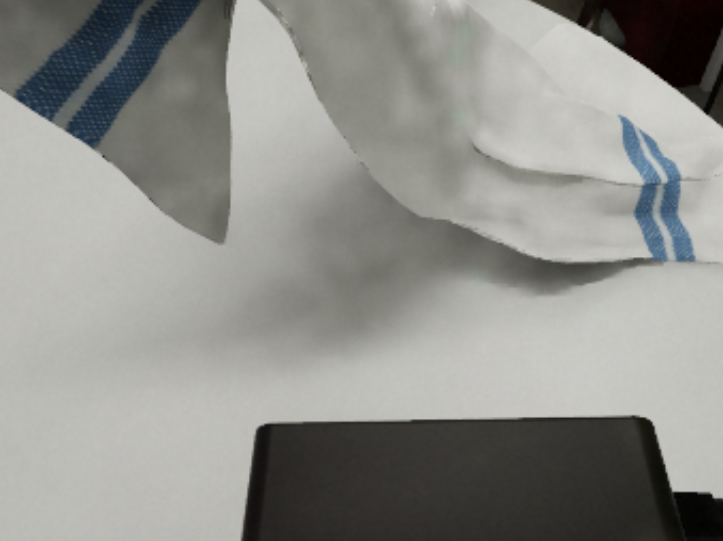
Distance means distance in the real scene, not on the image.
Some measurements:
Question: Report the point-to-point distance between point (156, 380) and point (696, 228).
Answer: 0.280 m

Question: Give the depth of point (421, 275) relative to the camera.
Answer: 0.274 m

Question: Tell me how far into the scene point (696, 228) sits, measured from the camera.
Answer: 0.243 m

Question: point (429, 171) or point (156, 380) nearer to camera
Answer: Point (429, 171)

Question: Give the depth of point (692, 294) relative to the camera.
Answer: 0.234 m

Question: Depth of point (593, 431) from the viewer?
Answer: 0.089 m

